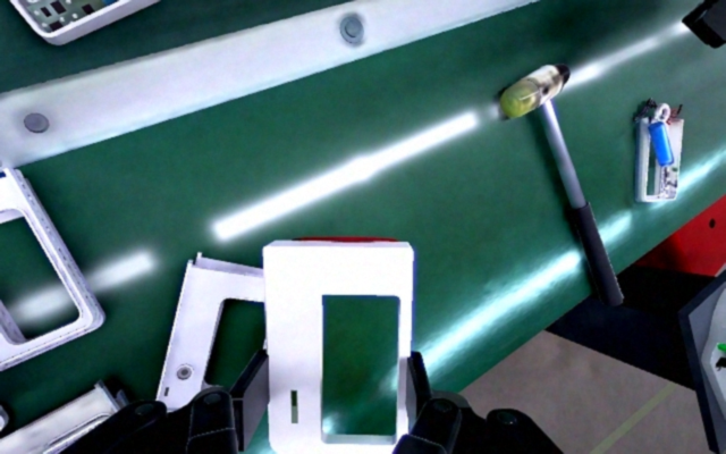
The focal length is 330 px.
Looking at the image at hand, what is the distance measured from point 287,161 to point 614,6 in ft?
1.32

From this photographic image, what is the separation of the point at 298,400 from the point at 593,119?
0.41 meters

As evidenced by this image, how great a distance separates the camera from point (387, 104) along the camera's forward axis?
0.910ft

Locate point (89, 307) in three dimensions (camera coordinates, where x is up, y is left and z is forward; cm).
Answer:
(-4.8, 16.5, 20.0)

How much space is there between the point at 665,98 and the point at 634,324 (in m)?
0.36

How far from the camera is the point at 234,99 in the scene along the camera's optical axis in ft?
0.77

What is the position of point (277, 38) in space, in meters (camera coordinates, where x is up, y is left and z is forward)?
(0.137, 0.062, 0.242)

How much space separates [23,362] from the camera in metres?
0.20

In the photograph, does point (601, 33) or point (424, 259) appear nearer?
point (424, 259)

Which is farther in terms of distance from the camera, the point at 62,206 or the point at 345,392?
the point at 345,392

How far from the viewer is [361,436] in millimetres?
153

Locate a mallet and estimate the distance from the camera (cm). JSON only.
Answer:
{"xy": [513, 106], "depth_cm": 30.0}

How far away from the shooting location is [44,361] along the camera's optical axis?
0.21m

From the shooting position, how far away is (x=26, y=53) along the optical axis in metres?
0.20

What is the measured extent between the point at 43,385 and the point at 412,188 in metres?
0.29

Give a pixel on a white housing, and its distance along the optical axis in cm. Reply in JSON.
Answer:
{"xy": [288, 261], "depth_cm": 13.8}

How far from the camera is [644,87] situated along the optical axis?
393mm

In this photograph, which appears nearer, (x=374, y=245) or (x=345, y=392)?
(x=374, y=245)

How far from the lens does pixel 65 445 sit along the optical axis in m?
0.20
